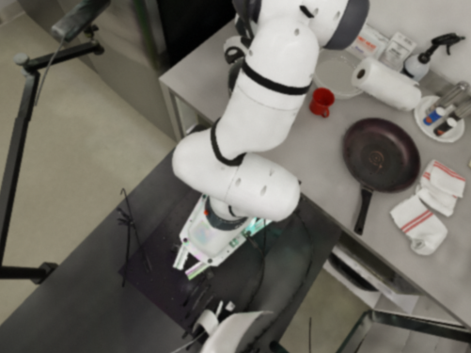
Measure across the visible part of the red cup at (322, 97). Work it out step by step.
Real span ≈ 11.0 cm
Opposite edges: (317, 114), (326, 88)
Span in the image = √((326 − 317)² + (114 − 88)²) = 28 px
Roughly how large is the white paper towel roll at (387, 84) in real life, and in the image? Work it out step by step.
Real span ≈ 29.8 cm
Opposite edges: (356, 67), (418, 102)
Span in the image = √((418 − 356)² + (102 − 67)²) = 71 px
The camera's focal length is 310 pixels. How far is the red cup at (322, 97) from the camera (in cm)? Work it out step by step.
Depth = focal length × real span ÷ span in the image = 310 × 11.0 ÷ 28 = 121.8 cm
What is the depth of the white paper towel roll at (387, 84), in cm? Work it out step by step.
Depth = focal length × real span ÷ span in the image = 310 × 29.8 ÷ 71 = 130.1 cm
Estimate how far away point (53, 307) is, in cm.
78.9
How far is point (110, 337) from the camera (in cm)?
78.2
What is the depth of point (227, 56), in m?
1.198
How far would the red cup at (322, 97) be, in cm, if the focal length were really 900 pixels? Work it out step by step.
Depth = focal length × real span ÷ span in the image = 900 × 11.0 ÷ 28 = 353.6 cm
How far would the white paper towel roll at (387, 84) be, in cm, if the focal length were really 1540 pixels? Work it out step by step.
Depth = focal length × real span ÷ span in the image = 1540 × 29.8 ÷ 71 = 646.4 cm
